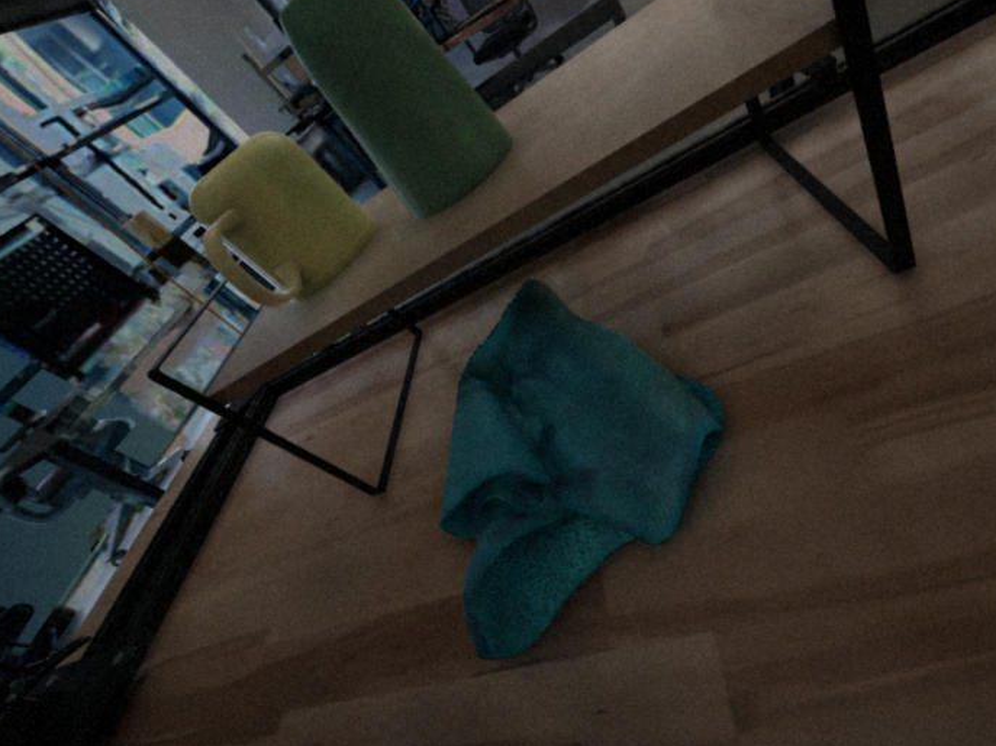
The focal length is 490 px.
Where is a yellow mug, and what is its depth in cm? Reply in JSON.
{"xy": [257, 200], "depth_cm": 29.7}
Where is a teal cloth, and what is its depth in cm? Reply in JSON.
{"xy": [526, 451], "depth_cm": 29.0}
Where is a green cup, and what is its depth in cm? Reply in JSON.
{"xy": [395, 83], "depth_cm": 26.0}
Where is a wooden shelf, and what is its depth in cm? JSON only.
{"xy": [728, 58], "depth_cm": 21.8}
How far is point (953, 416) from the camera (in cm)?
21.3
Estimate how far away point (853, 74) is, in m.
0.201
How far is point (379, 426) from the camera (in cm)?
46.7
